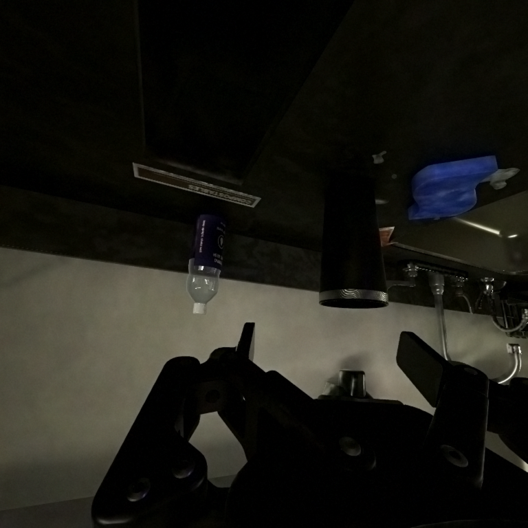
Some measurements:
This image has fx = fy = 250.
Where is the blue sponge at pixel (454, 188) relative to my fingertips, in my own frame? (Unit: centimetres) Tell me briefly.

Roughly 18.8 centimeters right, 11.1 centimeters up and 17.2 centimeters forward.

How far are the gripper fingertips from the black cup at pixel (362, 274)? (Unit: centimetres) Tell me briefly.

Something like 15.6 centimeters.

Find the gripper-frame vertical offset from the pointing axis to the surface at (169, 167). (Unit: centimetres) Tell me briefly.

Just 14.2 centimeters up.

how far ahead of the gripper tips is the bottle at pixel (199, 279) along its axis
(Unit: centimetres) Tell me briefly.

24.4 centimeters or so.

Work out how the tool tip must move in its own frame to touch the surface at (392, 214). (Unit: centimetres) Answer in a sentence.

You'd move 16.8 centimeters right, 8.0 centimeters up and 28.3 centimeters forward.

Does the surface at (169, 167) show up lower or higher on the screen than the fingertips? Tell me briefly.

The surface at (169, 167) is higher in the picture.

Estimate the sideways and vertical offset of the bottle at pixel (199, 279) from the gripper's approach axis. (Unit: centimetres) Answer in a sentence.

The in-plane displacement from the gripper axis to the bottle at pixel (199, 279) amounts to 15.9 centimeters left and 2.7 centimeters down.

